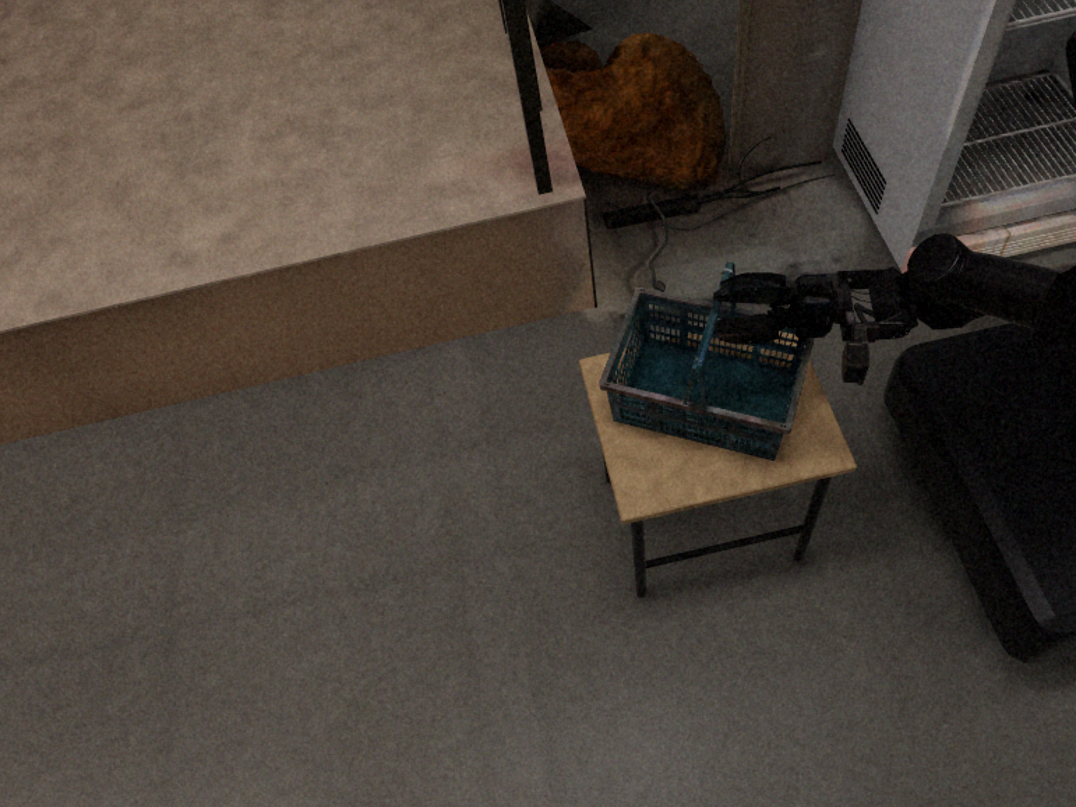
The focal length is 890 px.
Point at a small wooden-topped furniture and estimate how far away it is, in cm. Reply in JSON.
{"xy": [673, 472], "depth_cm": 142.0}
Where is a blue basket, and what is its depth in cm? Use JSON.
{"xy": [669, 380], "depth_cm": 150.9}
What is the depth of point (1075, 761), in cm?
151.6
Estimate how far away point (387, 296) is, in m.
1.967
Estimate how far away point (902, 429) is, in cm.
174.4
